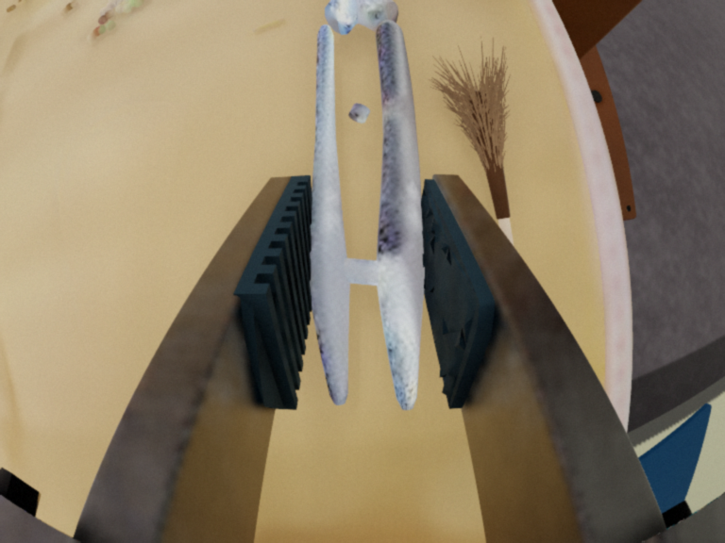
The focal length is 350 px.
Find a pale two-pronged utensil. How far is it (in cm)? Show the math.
Position in the image: (328, 294)
Edge pixels: (312, 205), (420, 205)
Apparent size = 420 - 312 = 108 px
Physical size ≈ 2.3 cm
Distance = focal length * physical size / apparent size = 350 * 2.3 / 108 = 7.5 cm
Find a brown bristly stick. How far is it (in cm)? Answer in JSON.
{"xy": [488, 145], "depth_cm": 8.0}
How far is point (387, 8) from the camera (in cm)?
7.3
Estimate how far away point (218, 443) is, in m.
0.029
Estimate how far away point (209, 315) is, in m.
0.035
